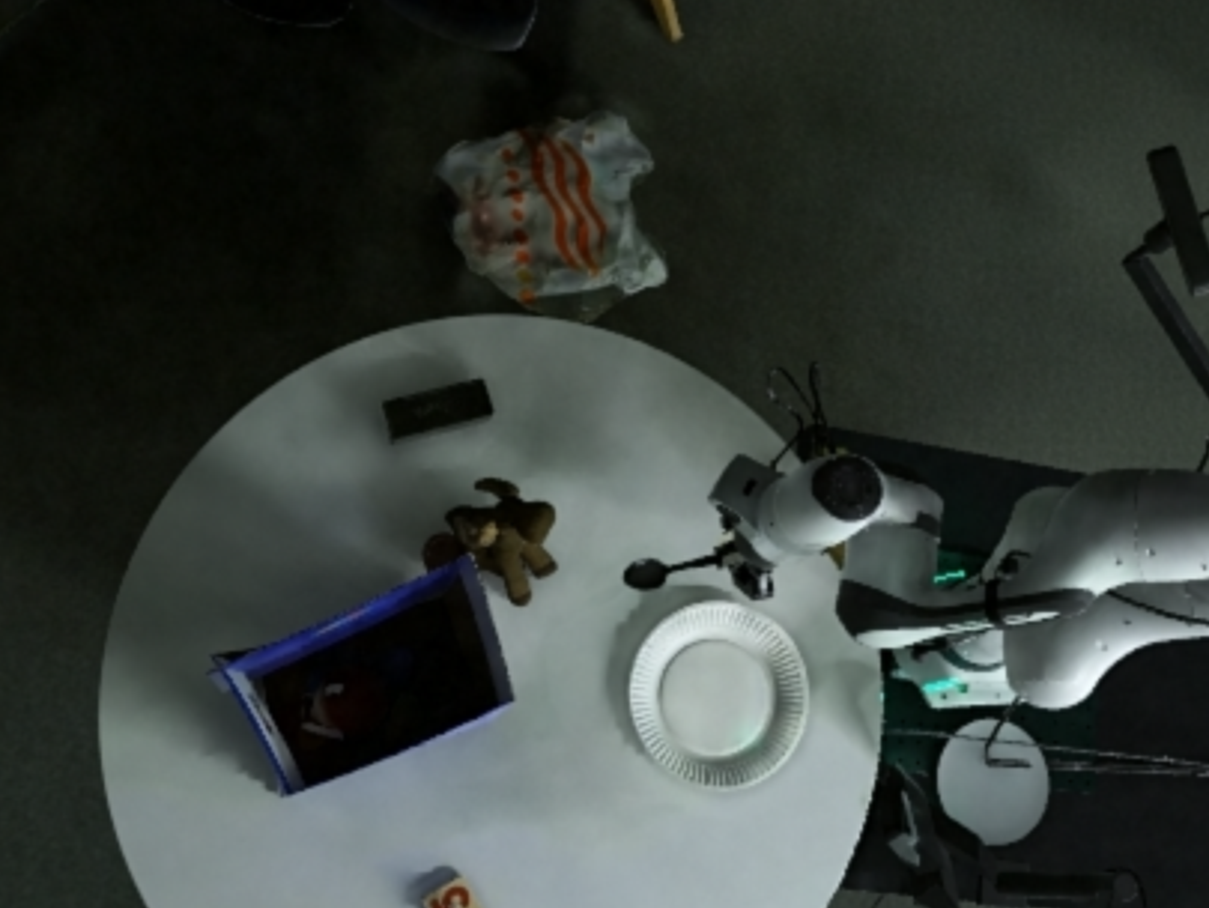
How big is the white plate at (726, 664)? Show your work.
Real span ≈ 22.5 cm
Opposite edges: (653, 628), (784, 759)
Span in the image = √((784 - 653)² + (759 - 628)²) = 185 px
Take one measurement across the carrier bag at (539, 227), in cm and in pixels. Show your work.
Real span ≈ 35.6 cm
Opposite edges: (460, 249), (632, 203)
Span in the image = √((632 - 460)² + (249 - 203)²) = 178 px
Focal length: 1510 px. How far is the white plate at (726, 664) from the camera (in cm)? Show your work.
Depth = focal length · real span / span in the image = 1510 · 22.5 / 185 = 183.6 cm
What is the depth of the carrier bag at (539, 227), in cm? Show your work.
Depth = focal length · real span / span in the image = 1510 · 35.6 / 178 = 302.0 cm
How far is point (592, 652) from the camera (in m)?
1.81
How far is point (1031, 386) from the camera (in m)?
3.34
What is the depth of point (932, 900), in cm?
193.8
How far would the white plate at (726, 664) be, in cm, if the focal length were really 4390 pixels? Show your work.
Depth = focal length · real span / span in the image = 4390 · 22.5 / 185 = 533.9 cm
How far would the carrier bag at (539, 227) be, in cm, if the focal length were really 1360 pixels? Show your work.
Depth = focal length · real span / span in the image = 1360 · 35.6 / 178 = 272.0 cm
